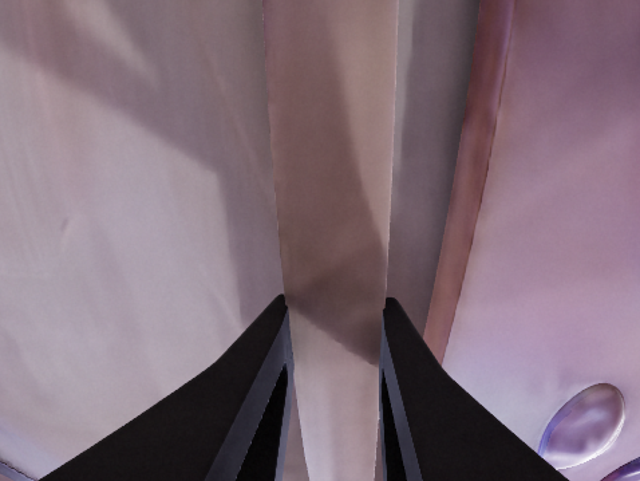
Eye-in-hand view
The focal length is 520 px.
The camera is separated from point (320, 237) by 0.09 m.
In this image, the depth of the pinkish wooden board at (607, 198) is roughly 0.10 m.
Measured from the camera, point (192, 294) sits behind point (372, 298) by 0.05 m.
